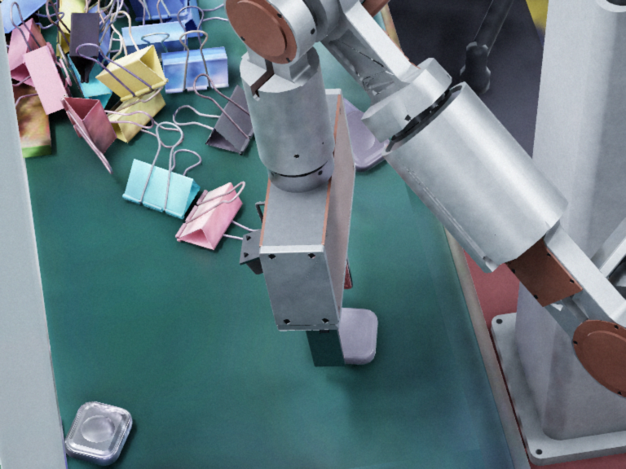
Prompt: If I'm looking through this camera, how far away is the black clip at <77, 31>? A rough figure will do.
Response: 1.8 m

Prompt: What's farther from the viewpoint: the blue binder clip at <187, 61> or pixel <244, 10>?
Response: The blue binder clip at <187, 61>

Prompt: In this picture, how far from the camera is the pink clip at <38, 69>? A rough figure will do.
Response: 1.8 m

Prompt: which one is more distant pixel <287, 139> or the yellow clip at <131, 74>
Response: The yellow clip at <131, 74>

Prompt: Depth estimate for pixel <460, 237>, please. A rough figure will do.
Response: 1.5 m

Prompt: Pixel <463, 372> is less than 2.9 m from camera, true? (Y/N)
Response: Y

